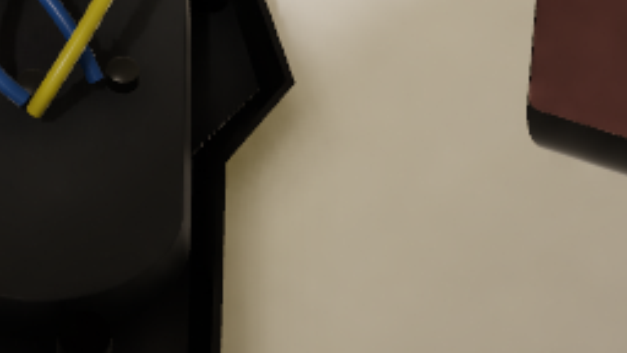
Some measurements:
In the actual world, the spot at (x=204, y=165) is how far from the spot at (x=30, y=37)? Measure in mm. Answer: 39 mm.
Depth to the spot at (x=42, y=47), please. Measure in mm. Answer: 216 mm.
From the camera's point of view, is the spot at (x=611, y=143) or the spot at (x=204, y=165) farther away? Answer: The spot at (x=204, y=165).
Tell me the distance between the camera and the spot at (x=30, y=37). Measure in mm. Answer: 216 mm.
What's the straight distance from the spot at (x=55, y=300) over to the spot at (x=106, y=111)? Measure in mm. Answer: 37 mm.
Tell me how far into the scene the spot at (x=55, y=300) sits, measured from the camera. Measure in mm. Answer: 193 mm.
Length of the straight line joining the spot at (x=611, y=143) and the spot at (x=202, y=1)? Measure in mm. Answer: 140 mm.
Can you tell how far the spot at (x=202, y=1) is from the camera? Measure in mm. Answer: 242 mm.
